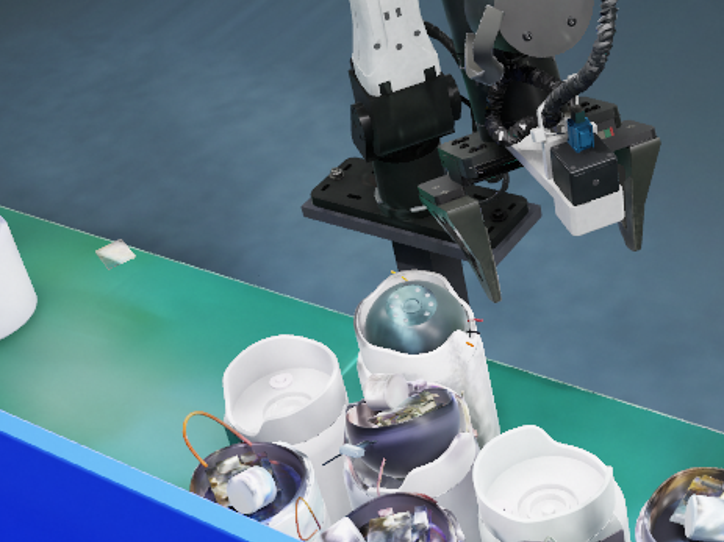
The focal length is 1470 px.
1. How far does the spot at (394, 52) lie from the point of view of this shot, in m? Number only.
1.18
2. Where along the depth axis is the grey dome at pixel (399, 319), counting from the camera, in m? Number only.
1.01
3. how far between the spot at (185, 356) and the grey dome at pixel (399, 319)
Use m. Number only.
0.29
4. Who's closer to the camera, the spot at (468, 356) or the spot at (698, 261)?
spot at (468, 356)
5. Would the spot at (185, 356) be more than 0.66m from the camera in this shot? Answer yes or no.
yes
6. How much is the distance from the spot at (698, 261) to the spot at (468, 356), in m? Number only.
1.45
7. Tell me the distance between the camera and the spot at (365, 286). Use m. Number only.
2.52
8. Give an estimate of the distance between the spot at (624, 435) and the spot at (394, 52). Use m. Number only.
0.35
